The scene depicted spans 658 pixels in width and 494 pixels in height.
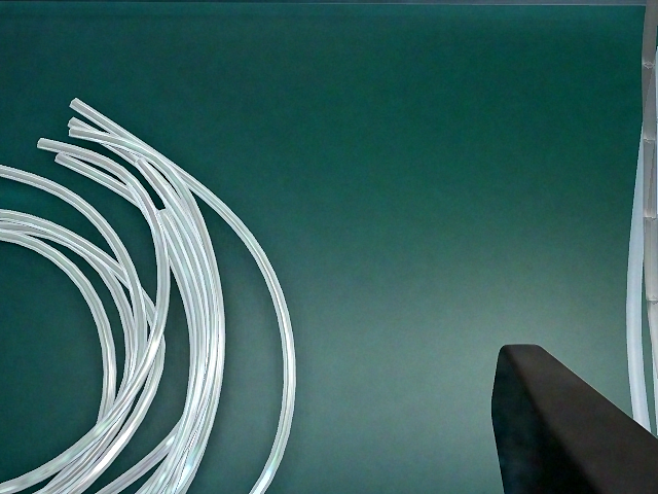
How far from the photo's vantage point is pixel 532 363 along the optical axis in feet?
0.23

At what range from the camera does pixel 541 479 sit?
63 mm

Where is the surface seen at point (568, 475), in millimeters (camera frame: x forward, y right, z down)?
(57, 20, 19)

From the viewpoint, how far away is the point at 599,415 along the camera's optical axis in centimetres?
6.2

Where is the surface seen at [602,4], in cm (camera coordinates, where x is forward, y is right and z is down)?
(32.0, 12.7, -11.2)

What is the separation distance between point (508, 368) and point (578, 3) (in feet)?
0.96

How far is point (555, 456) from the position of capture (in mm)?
59

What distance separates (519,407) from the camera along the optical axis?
6.8cm

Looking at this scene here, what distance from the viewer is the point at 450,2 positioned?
1.052 feet

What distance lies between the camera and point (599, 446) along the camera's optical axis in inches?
2.26

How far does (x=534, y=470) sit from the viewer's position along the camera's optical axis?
2.53 inches

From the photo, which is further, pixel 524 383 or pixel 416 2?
pixel 416 2

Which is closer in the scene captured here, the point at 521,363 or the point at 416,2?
the point at 521,363

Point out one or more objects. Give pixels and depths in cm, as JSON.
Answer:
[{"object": "long white strand", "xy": [79, 447], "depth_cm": 25.5}]
